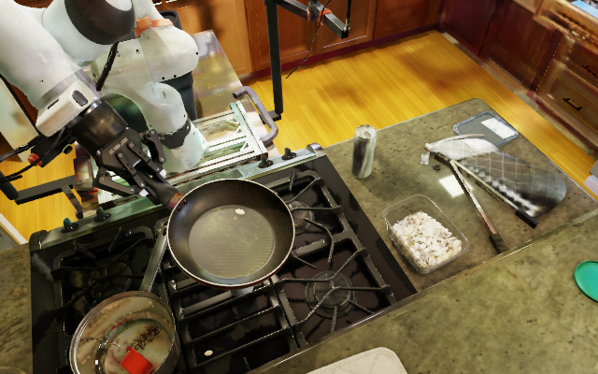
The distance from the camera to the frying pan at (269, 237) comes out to 729 millimetres.
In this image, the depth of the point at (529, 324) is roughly 729 millimetres.
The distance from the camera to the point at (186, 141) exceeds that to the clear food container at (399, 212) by 173 millimetres.
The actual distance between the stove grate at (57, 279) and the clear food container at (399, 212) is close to 804 millimetres.
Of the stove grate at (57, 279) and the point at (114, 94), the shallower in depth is the stove grate at (57, 279).
